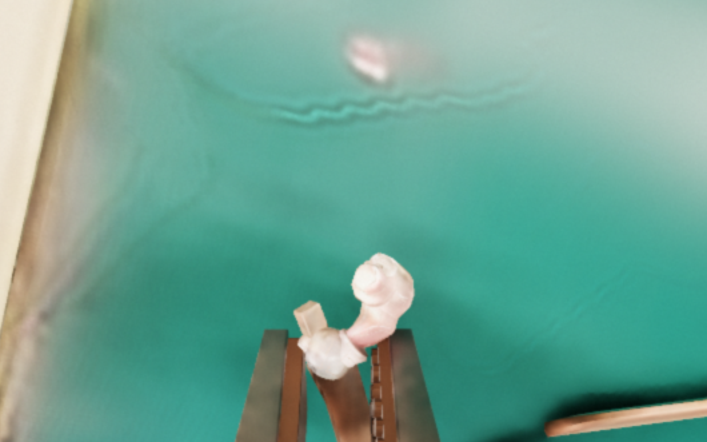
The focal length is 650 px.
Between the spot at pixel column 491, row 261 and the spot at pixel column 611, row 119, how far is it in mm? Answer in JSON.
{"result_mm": 40}
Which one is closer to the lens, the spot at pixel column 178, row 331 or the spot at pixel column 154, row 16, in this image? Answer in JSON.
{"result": "spot at pixel column 154, row 16"}
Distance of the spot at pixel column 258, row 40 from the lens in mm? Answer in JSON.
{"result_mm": 131}
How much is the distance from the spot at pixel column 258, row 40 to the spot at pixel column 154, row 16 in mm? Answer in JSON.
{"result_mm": 21}
